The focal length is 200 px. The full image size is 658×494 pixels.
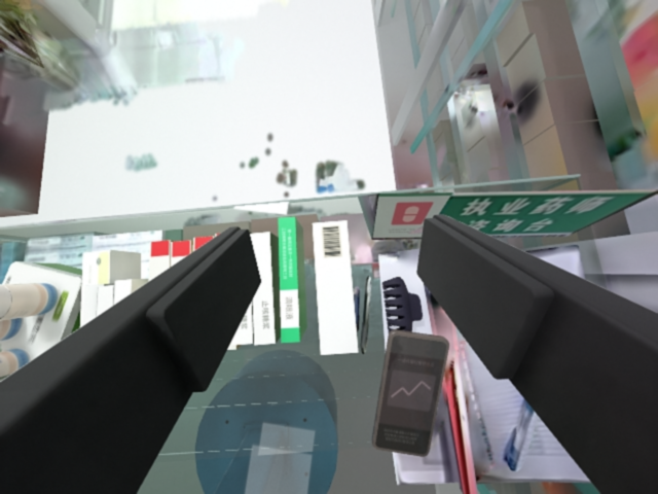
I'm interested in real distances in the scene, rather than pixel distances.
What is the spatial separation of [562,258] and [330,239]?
0.338m

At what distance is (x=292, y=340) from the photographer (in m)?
0.232

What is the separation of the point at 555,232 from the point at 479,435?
0.297m

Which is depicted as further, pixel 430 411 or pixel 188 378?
pixel 430 411

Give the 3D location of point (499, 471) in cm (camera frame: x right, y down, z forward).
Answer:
(22.1, 29.2, 26.2)

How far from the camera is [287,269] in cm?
24.3

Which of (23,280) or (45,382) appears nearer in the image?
(45,382)

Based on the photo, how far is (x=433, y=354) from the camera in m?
0.249

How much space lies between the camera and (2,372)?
0.232m

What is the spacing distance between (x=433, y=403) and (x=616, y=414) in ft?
0.998

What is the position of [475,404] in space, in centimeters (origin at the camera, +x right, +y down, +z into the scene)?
(18.9, 20.3, 26.1)

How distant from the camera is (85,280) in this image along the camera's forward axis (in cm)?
26.7

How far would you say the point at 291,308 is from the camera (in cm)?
23.7

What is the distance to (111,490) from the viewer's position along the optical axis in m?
0.027

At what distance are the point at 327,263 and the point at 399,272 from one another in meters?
0.143

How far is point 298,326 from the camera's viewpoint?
0.767 ft

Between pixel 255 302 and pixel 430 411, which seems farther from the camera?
pixel 430 411

